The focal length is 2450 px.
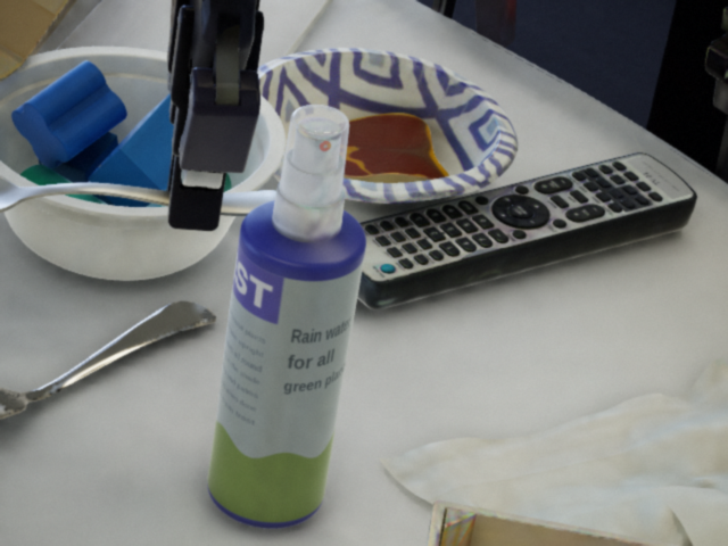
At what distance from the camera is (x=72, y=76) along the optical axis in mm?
1179

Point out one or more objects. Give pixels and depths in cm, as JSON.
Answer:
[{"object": "spray bottle", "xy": [315, 305], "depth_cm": 97.3}, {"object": "wavy blue block", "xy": [84, 109], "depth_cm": 118.0}, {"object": "remote control", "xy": [482, 237], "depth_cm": 120.9}, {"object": "fork", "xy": [195, 315], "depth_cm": 115.0}, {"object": "spoon", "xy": [14, 198], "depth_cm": 105.8}]

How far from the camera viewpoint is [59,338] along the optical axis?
113.3 centimetres

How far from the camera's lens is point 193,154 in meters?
1.01

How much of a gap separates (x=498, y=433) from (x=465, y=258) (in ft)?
0.37

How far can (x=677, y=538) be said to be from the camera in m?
1.06

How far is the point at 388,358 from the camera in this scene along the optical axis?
1154 mm

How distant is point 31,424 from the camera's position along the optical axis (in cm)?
107.8

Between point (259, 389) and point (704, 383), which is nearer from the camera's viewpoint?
point (259, 389)

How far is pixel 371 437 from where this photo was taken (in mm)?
1103

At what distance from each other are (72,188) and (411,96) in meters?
0.30

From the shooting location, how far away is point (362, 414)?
3.661 feet

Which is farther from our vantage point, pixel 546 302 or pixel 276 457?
pixel 546 302

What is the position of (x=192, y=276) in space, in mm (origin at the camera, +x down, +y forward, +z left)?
(2, 1188, 83)

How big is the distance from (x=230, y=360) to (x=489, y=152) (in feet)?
0.99

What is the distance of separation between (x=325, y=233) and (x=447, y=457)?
162 mm

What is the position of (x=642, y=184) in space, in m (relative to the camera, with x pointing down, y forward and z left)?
(-0.046, 1.267, -0.144)

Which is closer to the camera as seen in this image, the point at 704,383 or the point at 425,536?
the point at 425,536
